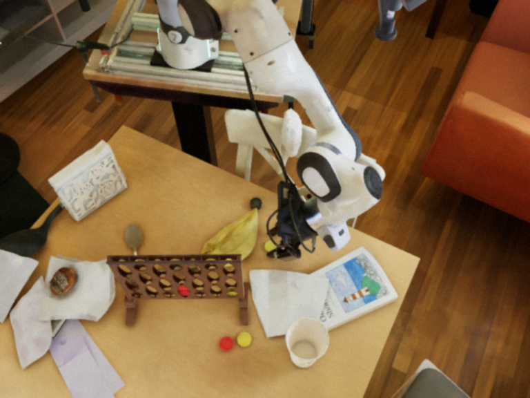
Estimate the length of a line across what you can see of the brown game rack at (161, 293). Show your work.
Real span ≈ 28.4 cm
Opposite edges: (123, 290), (248, 289)
Apparent span = √((248 - 123)² + (290 - 289)²) = 125 px
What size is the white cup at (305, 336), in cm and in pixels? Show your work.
Real span ≈ 9.1 cm
Opposite edges: (299, 318), (315, 361)
Apparent span = √((315 - 299)² + (361 - 318)²) = 46 px
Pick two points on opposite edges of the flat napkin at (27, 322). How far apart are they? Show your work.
Real span ≈ 7.4 cm
Opposite edges: (12, 326), (43, 320)
Apparent span = √((43 - 12)² + (326 - 320)²) = 32 px
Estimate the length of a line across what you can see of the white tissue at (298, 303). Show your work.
Real span ≈ 16.2 cm
Opposite edges: (254, 303), (324, 303)
Apparent span = 324 - 254 = 70 px
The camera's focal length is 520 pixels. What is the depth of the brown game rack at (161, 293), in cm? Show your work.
Distance from the camera = focal length × real span / apparent span = 520 × 28.4 / 125 = 118.1 cm
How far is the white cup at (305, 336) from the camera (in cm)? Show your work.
Distance from the camera = focal length × real span / apparent span = 520 × 9.1 / 46 = 102.9 cm
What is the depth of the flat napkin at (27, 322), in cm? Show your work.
Distance from the camera = focal length × real span / apparent span = 520 × 7.4 / 32 = 120.2 cm
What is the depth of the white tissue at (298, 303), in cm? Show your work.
Distance from the camera = focal length × real span / apparent span = 520 × 16.2 / 70 = 120.3 cm
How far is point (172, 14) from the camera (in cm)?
135.6
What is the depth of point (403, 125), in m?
2.478
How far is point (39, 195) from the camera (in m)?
2.250
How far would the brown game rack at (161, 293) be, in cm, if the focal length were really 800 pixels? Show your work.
Distance from the camera = focal length × real span / apparent span = 800 × 28.4 / 125 = 181.8 cm
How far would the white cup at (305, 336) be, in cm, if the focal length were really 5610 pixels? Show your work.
Distance from the camera = focal length × real span / apparent span = 5610 × 9.1 / 46 = 1109.8 cm
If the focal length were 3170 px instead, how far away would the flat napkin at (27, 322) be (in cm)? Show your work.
Distance from the camera = focal length × real span / apparent span = 3170 × 7.4 / 32 = 733.1 cm
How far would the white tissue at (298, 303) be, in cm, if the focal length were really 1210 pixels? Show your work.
Distance from the camera = focal length × real span / apparent span = 1210 × 16.2 / 70 = 280.0 cm
